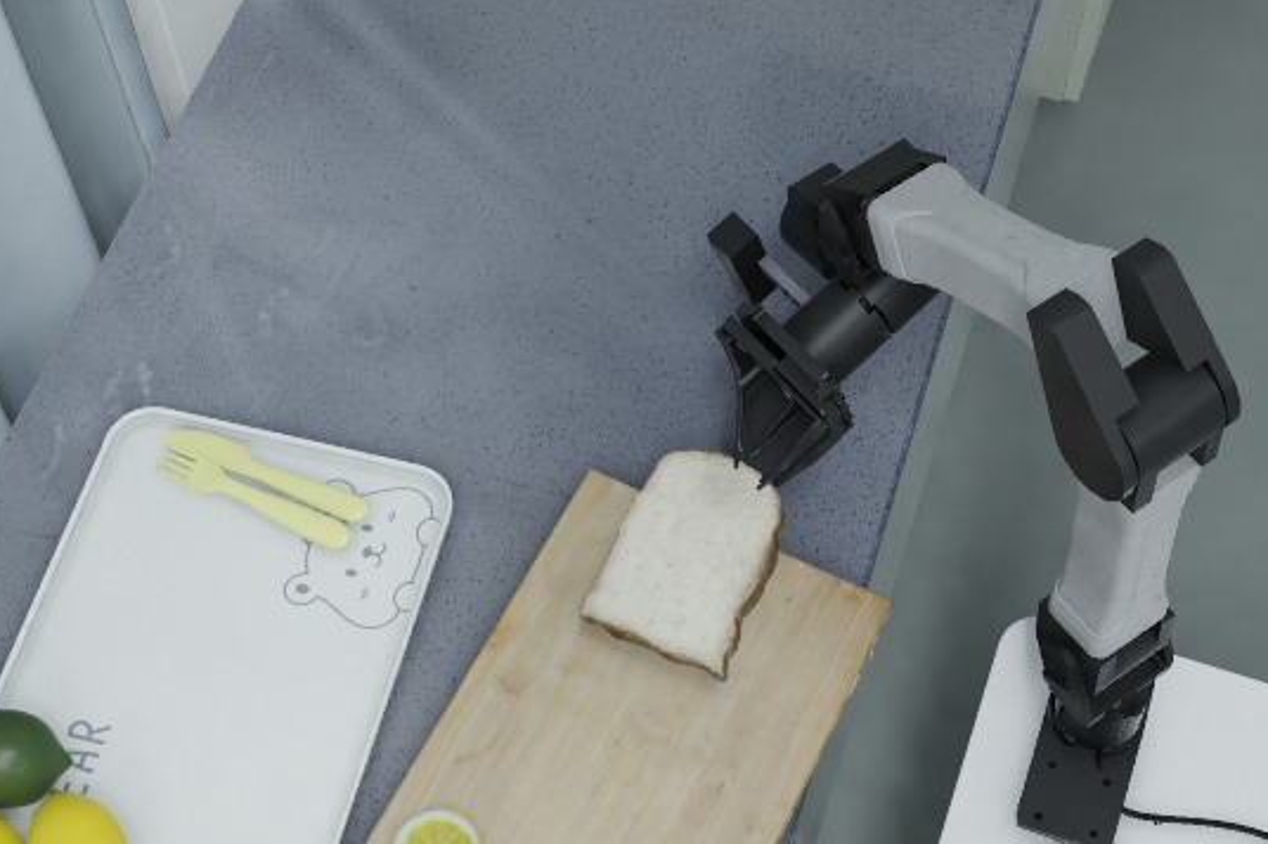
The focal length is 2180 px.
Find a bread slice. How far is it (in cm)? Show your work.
Pixel: (717, 518)
Edges: (650, 650), (733, 459)
Apparent size = sqrt((733 - 650)**2 + (650 - 459)**2) = 208 px
True size ~ 13.8 cm
Distance from the camera = focal length * true size / apparent size = 2180 * 13.8 / 208 = 144.6 cm
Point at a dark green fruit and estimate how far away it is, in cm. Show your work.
Pixel: (5, 757)
Edges: (10, 709), (10, 808)
Apparent size = 808 - 709 = 99 px
True size ~ 6.3 cm
Distance from the camera = focal length * true size / apparent size = 2180 * 6.3 / 99 = 138.7 cm
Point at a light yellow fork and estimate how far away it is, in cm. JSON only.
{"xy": [277, 509], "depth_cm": 154.1}
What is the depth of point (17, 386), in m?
1.73
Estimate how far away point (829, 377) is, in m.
1.43
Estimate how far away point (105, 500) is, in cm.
155.4
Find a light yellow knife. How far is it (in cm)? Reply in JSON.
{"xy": [228, 455], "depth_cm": 156.6}
